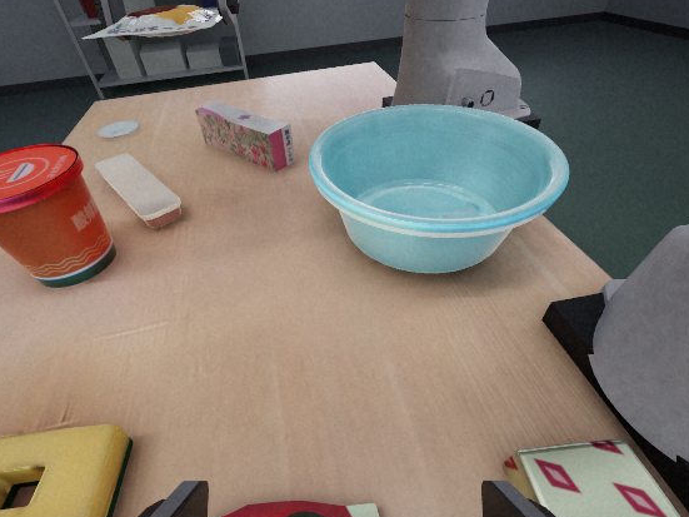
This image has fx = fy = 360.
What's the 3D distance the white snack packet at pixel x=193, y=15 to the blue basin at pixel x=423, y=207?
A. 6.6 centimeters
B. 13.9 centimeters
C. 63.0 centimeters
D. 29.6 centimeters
D. 29.6 centimeters
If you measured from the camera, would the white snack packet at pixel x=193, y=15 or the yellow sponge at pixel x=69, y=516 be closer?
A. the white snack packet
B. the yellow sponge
B. the yellow sponge
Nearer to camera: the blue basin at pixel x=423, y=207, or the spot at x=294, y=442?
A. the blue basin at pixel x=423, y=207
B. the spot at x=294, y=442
B. the spot at x=294, y=442
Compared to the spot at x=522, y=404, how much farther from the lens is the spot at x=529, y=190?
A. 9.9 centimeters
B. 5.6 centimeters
A. 9.9 centimeters
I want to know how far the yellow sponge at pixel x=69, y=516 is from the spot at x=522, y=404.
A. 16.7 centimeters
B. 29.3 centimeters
B. 29.3 centimeters
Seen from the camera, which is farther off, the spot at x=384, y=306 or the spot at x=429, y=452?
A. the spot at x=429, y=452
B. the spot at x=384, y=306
B. the spot at x=384, y=306
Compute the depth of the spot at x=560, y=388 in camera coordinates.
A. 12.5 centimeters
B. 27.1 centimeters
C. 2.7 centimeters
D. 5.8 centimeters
B. 27.1 centimeters
